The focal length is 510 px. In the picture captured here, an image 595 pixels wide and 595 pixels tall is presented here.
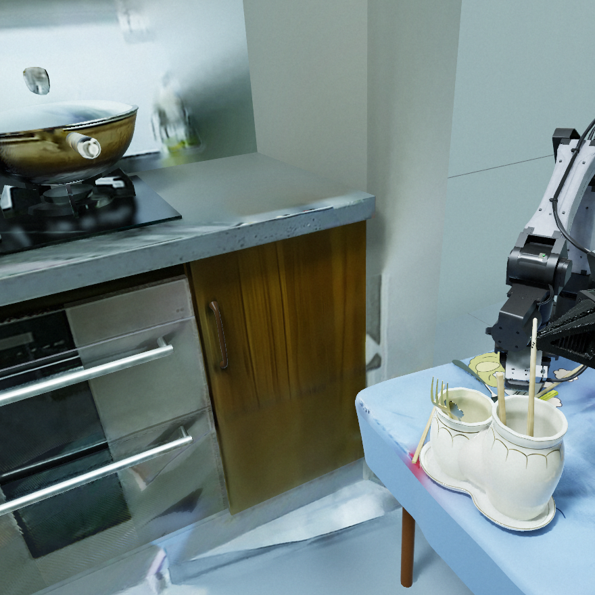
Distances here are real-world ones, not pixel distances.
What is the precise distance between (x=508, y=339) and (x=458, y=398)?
0.431 feet

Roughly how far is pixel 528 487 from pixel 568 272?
0.337 meters

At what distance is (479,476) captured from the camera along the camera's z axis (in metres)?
0.675

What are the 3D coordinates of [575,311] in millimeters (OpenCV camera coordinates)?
(312, 16, 568)

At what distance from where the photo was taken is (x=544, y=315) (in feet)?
2.684

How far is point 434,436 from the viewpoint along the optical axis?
718mm

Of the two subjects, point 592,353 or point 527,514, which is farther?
point 527,514

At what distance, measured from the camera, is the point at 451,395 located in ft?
2.416

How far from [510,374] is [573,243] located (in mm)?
228

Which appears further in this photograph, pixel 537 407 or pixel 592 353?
pixel 537 407

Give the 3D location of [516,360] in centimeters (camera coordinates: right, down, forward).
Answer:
(36.6, 10.4, 84.2)

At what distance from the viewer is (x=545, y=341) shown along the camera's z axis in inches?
22.04

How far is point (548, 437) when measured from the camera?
1.929 ft

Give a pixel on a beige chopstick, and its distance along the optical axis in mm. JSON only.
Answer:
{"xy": [533, 359], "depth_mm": 574}

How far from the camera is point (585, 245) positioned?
967 millimetres

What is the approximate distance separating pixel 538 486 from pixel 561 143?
0.546m

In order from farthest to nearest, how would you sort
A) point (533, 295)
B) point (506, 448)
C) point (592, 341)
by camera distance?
1. point (533, 295)
2. point (506, 448)
3. point (592, 341)

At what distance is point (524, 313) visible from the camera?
2.476 feet
